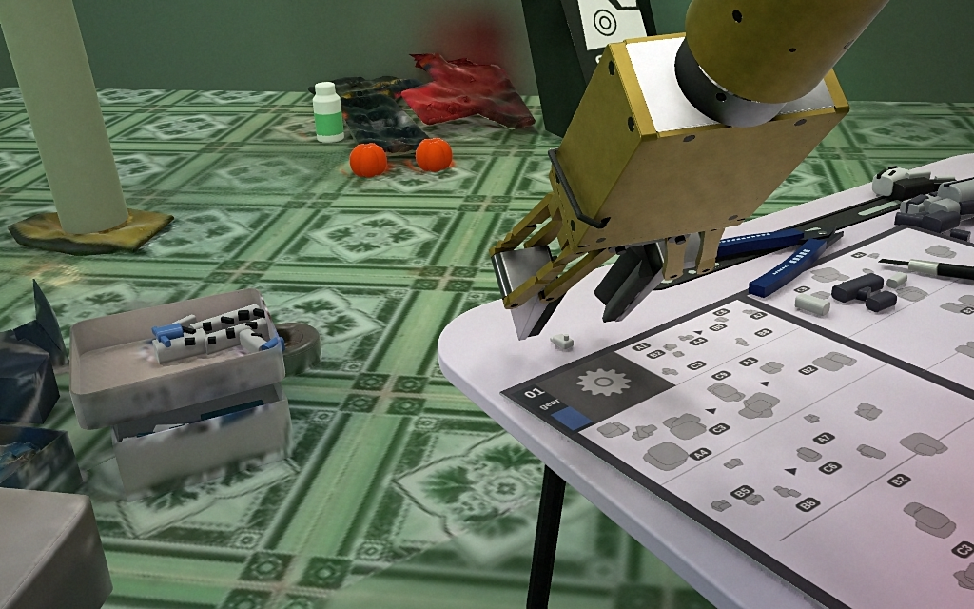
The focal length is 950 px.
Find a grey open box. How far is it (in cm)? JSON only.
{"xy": [133, 375], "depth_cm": 97.2}
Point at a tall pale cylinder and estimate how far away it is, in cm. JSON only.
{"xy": [52, 109], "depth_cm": 140.1}
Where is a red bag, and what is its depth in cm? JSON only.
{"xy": [488, 93], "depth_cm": 205.1}
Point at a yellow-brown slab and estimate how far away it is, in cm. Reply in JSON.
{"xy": [134, 233], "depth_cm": 148.5}
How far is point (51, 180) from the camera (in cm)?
146.1
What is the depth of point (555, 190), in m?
0.41
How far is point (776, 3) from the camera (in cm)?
26.8
